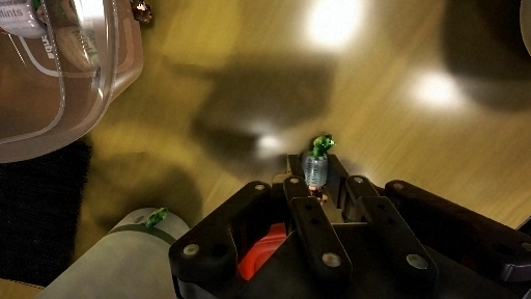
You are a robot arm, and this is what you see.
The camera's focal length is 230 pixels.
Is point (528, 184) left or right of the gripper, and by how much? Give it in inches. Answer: right: 6.8
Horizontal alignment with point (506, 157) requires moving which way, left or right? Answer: right
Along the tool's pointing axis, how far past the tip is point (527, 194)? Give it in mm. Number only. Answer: 5
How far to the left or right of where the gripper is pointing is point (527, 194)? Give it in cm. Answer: right: 17.6
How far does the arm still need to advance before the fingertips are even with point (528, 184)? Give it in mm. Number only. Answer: 5
